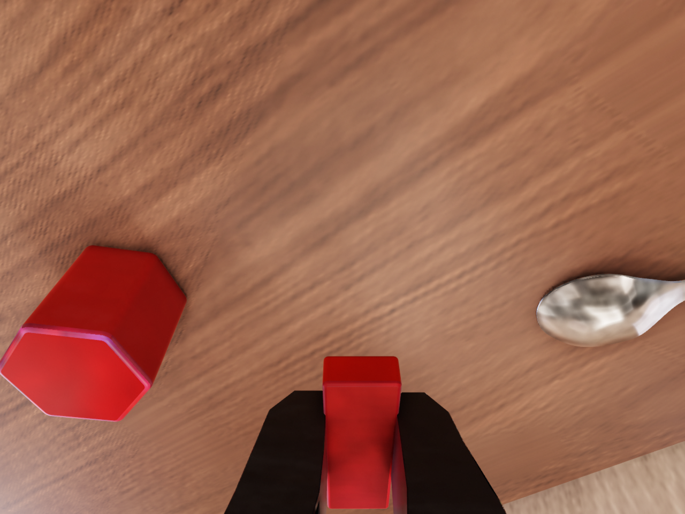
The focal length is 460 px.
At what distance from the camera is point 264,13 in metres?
0.116

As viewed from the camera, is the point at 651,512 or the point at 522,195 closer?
the point at 522,195

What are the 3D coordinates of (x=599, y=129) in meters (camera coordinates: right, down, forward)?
(0.074, -0.037, 0.134)

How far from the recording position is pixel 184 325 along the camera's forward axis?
0.566ft

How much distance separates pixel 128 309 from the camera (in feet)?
0.432

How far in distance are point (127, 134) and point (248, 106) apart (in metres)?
0.036

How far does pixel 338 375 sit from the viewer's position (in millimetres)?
98

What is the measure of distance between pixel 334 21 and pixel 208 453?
7.50 inches

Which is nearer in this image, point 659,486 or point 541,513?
point 659,486

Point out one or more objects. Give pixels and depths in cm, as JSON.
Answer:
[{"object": "red hexagonal prism", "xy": [95, 333], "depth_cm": 12.1}, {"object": "spoon", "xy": [613, 308], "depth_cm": 15.7}]

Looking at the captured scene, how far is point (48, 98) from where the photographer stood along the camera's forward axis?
0.126 metres

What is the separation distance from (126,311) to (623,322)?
16.0cm

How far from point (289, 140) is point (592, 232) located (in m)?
0.103

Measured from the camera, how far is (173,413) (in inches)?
7.88

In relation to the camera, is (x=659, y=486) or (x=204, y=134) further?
(x=659, y=486)

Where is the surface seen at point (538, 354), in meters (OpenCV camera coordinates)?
(0.078, 0.039, 0.184)

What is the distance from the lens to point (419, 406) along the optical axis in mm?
104

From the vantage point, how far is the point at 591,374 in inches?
7.54
